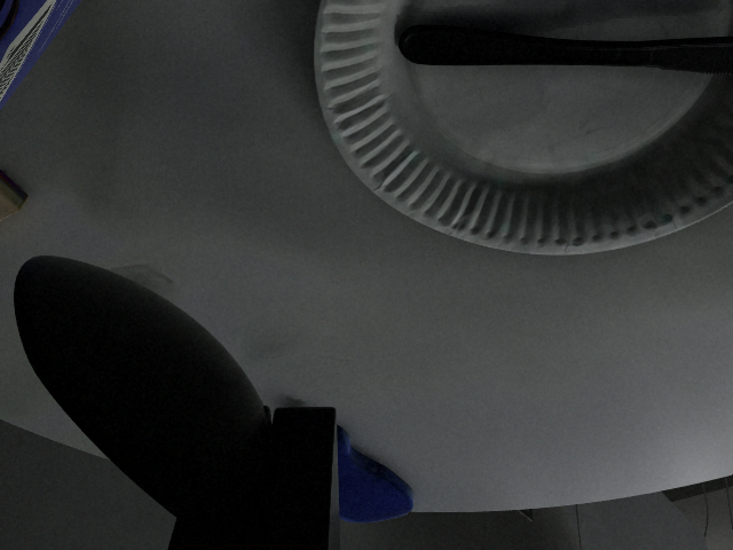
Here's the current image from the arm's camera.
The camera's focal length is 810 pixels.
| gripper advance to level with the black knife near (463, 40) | 29.2 cm |
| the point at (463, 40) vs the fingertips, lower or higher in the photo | Higher |
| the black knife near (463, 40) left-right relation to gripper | Right |
